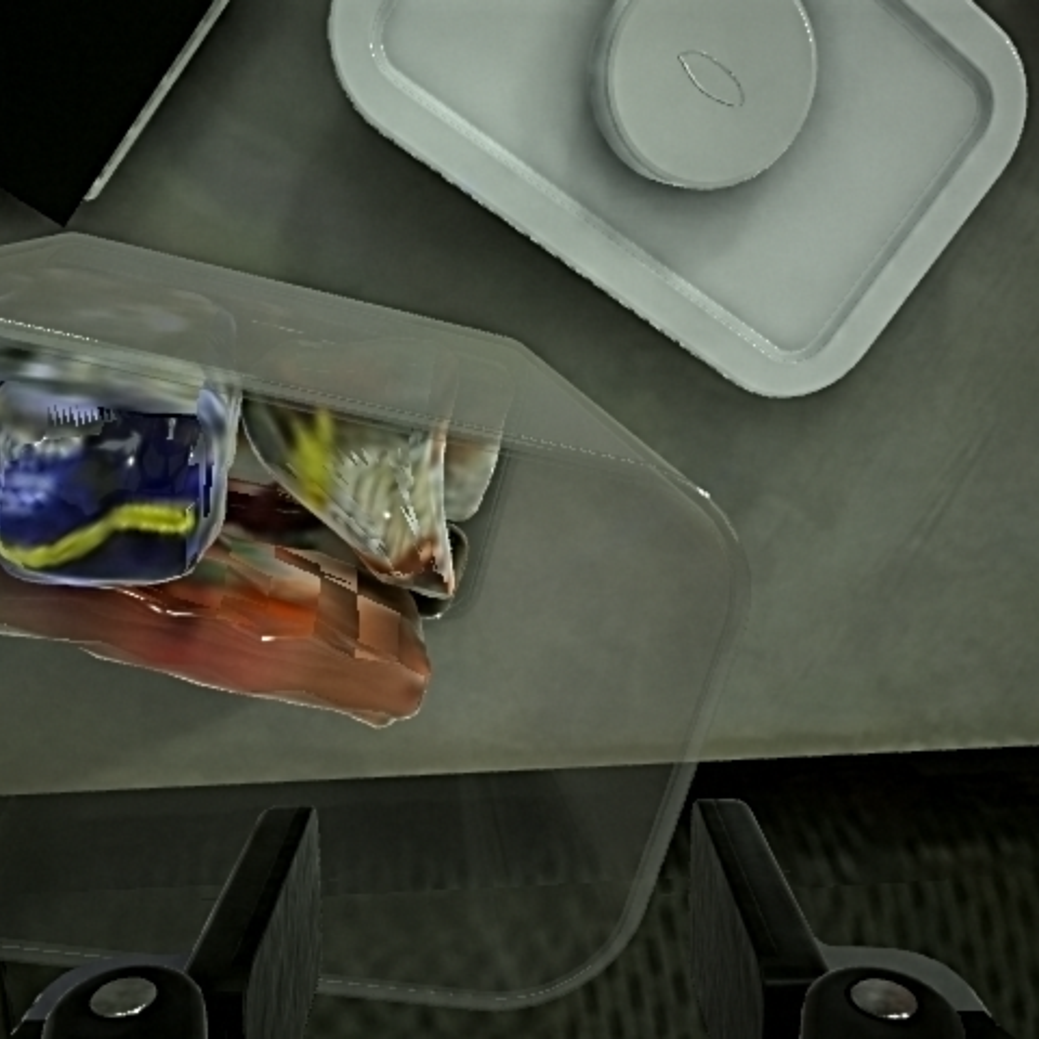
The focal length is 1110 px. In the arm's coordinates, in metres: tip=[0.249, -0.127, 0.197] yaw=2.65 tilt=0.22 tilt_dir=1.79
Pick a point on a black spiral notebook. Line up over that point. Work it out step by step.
Black spiral notebook: at (76, 87)
Where the gripper would land: (419, 481)
Gap right in the picture: about -0.075 m
Gap up in the picture: about 0.091 m
Picture right, in the arm's axes = (cos(yaw), sin(yaw)) = (cos(2.65), sin(2.65)) = (-0.882, 0.472)
Picture up, in the arm's axes = (-sin(yaw), cos(yaw)) = (-0.472, -0.882)
Move = gap right * picture right + gap up * picture up = -0.075 * (-0.882, 0.472) + 0.091 * (-0.472, -0.882) = (0.023, -0.116) m
Target = tip + move = (0.249, -0.127) + (0.023, -0.116) = (0.272, -0.243) m
Distance to move = sqrt(0.023^2 + (-0.116)^2) = 0.118 m
Lined up before moving (within 0.02 m)? 0.118 >= 0.02, so no
